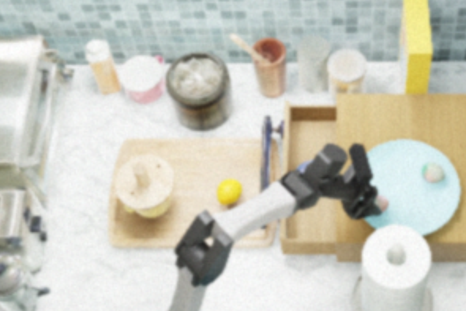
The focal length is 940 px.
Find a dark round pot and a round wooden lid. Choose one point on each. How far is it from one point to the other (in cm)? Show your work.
Dark round pot: at (199, 112), depth ≈ 238.6 cm
Round wooden lid: at (157, 183), depth ≈ 224.5 cm
Difference in the image plane ≈ 18.8 cm
Depth difference = 238.6 - 224.5 = 14.1 cm
Distance = √(difference in the image plane² + depth difference²) = √(18.8² + 14.1²) = 23.5 cm
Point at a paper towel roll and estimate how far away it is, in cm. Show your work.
Location: (392, 284)
Opposite edges: (362, 277), (428, 277)
Size in pixels = 428 - 362 = 66 px
Physical size ≈ 13.9 cm
Distance from the camera = focal length × physical size / size in pixels = 940 × 13.9 / 66 = 198.0 cm
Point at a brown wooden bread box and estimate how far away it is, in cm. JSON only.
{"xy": [315, 125], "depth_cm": 243.2}
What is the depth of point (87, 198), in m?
2.382
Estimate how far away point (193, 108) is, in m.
2.367
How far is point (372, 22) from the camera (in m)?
2.431
